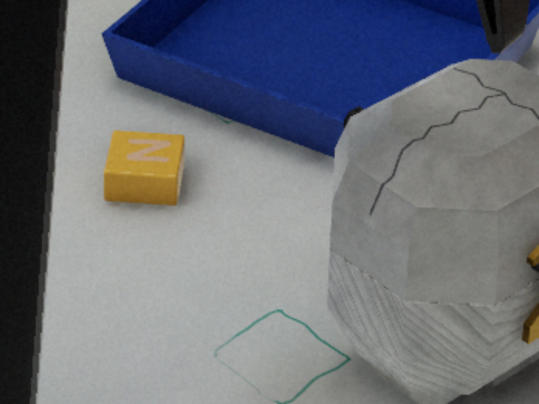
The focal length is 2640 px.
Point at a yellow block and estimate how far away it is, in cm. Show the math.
Position in the image: (160, 171)
Edge pixels: (105, 165), (182, 170)
Apparent size = √((182 - 105)² + (170 - 165)²) = 77 px
Actual size ≈ 3.1 cm
Distance from the camera = focal length · actual size / apparent size = 2640 · 3.1 / 77 = 106.3 cm
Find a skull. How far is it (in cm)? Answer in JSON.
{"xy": [463, 335], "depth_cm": 92.4}
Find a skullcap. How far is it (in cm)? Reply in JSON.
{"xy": [471, 135], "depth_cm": 91.4}
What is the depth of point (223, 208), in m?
1.063
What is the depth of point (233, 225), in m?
1.054
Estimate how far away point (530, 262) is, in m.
0.916
